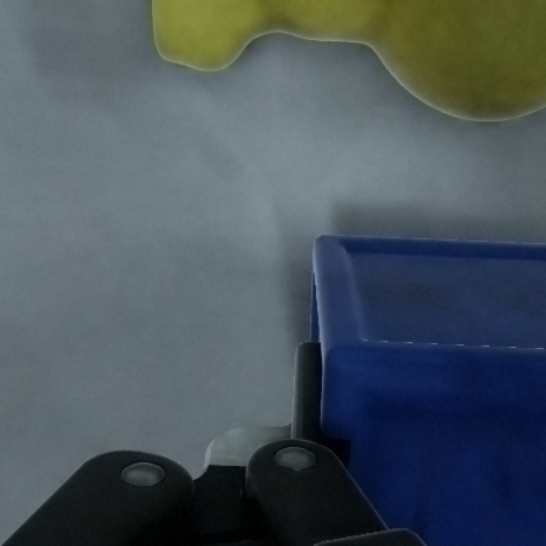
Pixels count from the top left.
**Question:** Can you tell if the surface at (123,138) is more than 27 cm away from the camera? (Y/N)
**Answer:** N.

**Question:** What is the depth value of the surface at (314,214)? Measure in cm. Roughly is fine. Reply in plain English.
**Answer:** The surface at (314,214) lies at roughly 20 cm from the camera.

**Question:** Which is more close to camera, the surface at (185,87) or the surface at (218,5)? Reply in plain English.
**Answer:** Weighing the surface at (185,87) against the surface at (218,5) for camera distance, the nearer is the surface at (218,5).

**Question:** please estimate depth for the surface at (64,41)
Measure in cm. Roughly is fine. Reply in plain English.
**Answer:** The surface at (64,41) has a depth from the camera of 19 cm.

